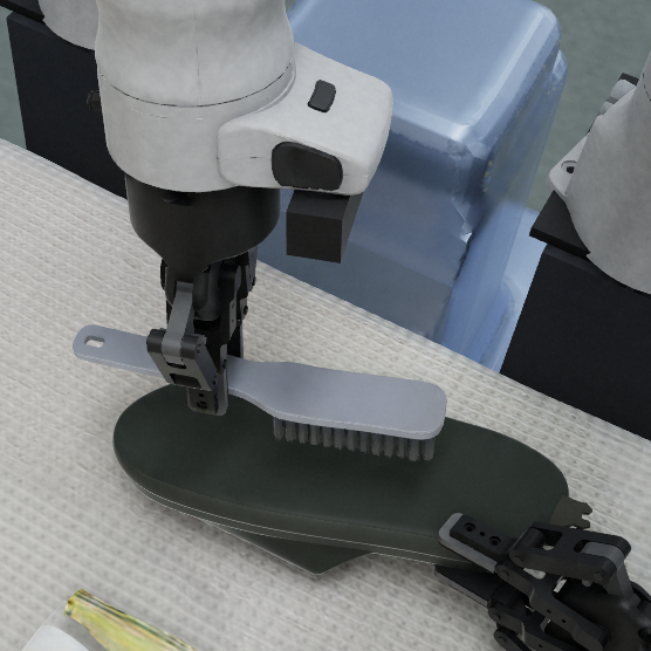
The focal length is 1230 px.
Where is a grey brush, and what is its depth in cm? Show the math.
Position in the image: (297, 408)
Edges: (228, 393), (442, 425)
Apparent size = sqrt((442 - 228)**2 + (425 - 393)**2) = 216 px
True size ~ 11.8 cm
Distance from the camera = focal length * true size / apparent size = 1230 * 11.8 / 216 = 67.2 cm
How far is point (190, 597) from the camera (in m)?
0.751
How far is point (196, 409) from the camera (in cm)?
67.7
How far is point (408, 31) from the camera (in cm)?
102.4
